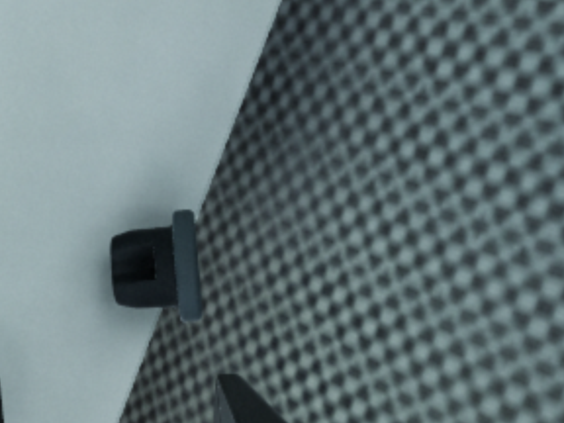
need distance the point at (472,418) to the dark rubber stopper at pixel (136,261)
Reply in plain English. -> Just about 5.9 cm.
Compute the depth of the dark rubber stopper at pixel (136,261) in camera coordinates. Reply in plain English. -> The camera is 14.0 cm from the dark rubber stopper at pixel (136,261).
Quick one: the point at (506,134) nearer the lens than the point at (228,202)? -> yes
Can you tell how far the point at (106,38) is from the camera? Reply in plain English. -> Roughly 14.2 cm.
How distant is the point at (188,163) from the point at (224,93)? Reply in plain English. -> They're about 1.4 cm apart.
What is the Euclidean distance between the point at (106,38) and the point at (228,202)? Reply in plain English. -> About 5.2 cm, straight-line.
